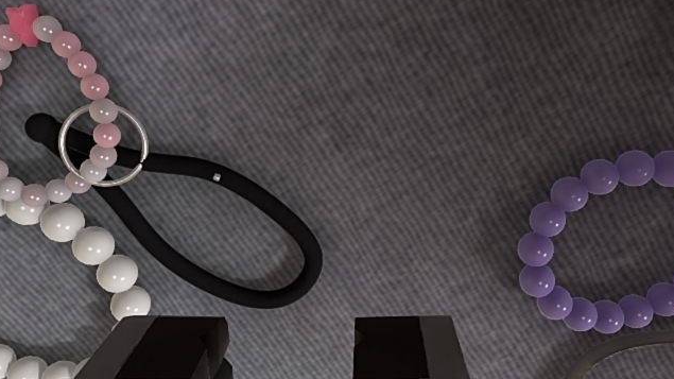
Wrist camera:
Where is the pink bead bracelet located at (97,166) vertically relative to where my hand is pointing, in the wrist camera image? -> up 1.3 centimetres
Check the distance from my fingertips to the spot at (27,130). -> roughly 10.6 centimetres
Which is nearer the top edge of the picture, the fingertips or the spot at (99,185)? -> the spot at (99,185)
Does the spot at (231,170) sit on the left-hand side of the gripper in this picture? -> yes
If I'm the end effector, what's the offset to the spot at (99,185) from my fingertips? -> left 6.1 centimetres; up 0.7 centimetres; forward 6.5 centimetres
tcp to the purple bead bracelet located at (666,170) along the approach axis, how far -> roughly 6.0 centimetres
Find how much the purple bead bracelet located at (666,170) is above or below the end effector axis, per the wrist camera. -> up 1.3 centimetres
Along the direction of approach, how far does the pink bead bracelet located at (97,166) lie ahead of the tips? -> roughly 6.2 centimetres
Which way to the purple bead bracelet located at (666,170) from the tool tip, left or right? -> right
